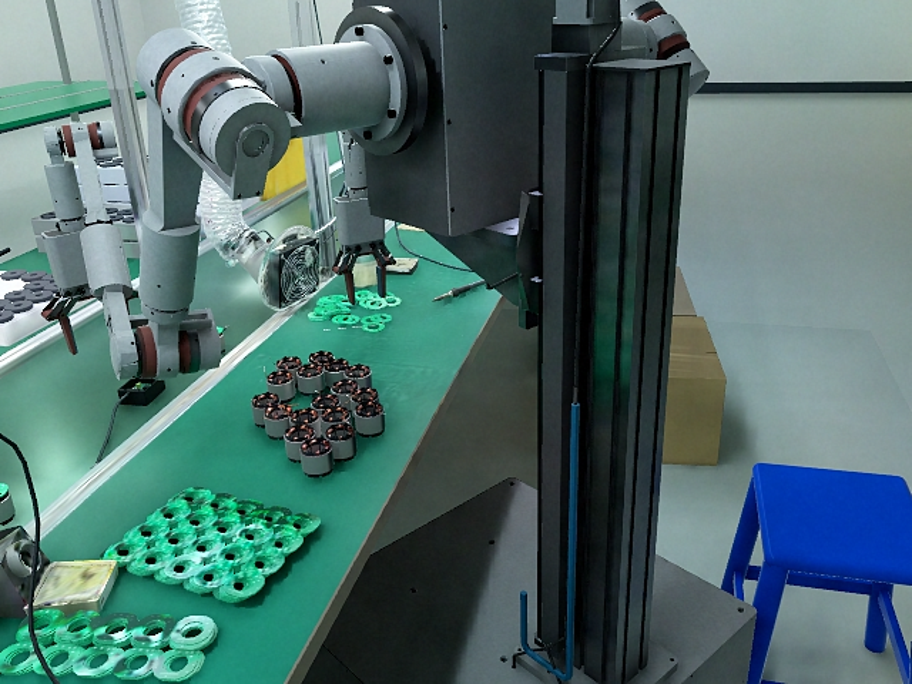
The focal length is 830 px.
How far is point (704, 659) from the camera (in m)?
1.258
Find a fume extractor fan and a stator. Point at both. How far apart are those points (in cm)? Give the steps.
Fume extractor fan: at (294, 250), depth ≈ 164.4 cm
Stator: at (275, 428), depth ≈ 122.7 cm
Gap in the image plane ≈ 31.4 cm
Depth gap = 164.4 - 122.7 = 41.7 cm
Total distance = sqrt(gap in the image plane^2 + depth gap^2) = sqrt(31.4^2 + 41.7^2) = 52.2 cm
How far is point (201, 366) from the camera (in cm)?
112.0
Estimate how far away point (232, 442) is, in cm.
123.8
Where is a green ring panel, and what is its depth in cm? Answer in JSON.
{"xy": [210, 510], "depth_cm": 104.9}
